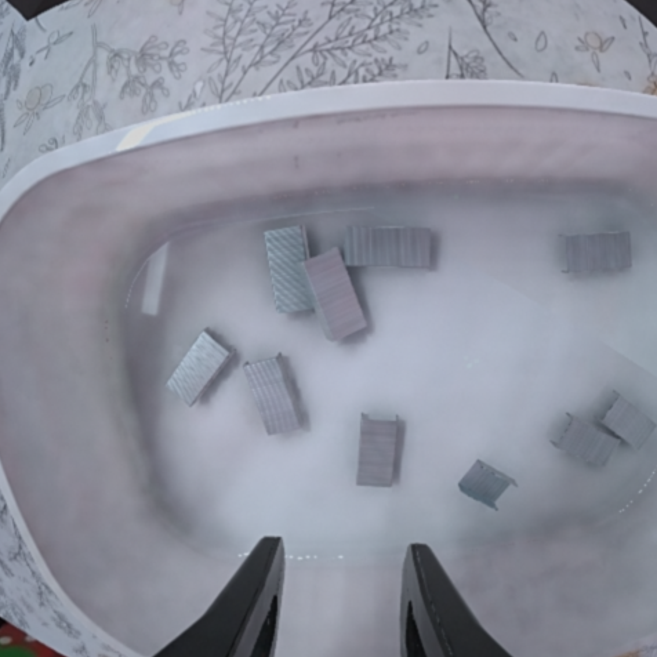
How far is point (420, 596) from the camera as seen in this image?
7.1cm

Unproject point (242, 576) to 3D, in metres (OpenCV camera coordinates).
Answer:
(-0.018, 0.049, 0.074)

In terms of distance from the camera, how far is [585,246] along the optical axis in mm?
123

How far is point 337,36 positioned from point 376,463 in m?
0.150

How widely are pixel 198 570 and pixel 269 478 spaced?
5.4 cm

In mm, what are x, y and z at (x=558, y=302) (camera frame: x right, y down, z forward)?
(79, -9, 133)

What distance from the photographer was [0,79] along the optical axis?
139 millimetres

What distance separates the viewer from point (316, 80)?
0.425 feet

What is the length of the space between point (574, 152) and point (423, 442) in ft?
0.355

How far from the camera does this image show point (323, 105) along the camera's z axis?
0.069 metres

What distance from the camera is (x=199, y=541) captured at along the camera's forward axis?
165 mm

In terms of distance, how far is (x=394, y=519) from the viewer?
15.6cm

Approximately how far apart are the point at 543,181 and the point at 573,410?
8.4 centimetres

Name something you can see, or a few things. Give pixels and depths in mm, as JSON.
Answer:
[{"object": "grey staples", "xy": [377, 461], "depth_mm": 144}]

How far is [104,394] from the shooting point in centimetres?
14.8

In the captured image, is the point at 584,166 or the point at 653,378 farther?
the point at 653,378

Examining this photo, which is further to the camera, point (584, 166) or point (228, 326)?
point (228, 326)

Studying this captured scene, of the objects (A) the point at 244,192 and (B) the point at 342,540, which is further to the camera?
(B) the point at 342,540
